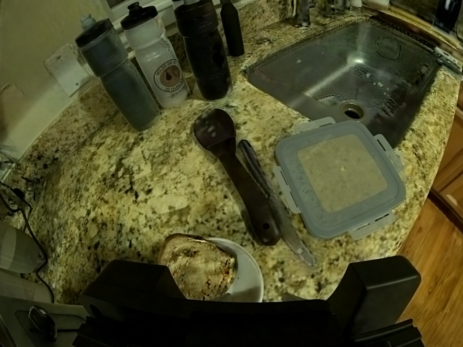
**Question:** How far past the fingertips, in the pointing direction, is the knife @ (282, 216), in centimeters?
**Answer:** That'd be 14.4 centimeters.

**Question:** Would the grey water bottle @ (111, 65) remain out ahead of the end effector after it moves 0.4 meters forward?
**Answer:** no

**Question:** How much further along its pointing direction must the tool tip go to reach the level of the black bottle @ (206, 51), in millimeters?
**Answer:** The black bottle @ (206, 51) is 260 millimeters ahead.

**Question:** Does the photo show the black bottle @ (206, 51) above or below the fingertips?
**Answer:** In the photo, the black bottle @ (206, 51) is above the fingertips.

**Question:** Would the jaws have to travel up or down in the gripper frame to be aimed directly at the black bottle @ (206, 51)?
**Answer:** In the gripper's own frame, the vertical direction toward the black bottle @ (206, 51) is up.

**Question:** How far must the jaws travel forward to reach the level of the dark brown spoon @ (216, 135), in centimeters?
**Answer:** Estimated 26.0 centimeters.

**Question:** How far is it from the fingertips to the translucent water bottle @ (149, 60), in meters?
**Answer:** Looks like 0.388 meters.

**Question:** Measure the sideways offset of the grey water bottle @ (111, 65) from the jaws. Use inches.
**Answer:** Roughly 9.2 inches to the left for the grey water bottle @ (111, 65).

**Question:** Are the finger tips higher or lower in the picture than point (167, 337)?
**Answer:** The finger tips are higher in the picture.

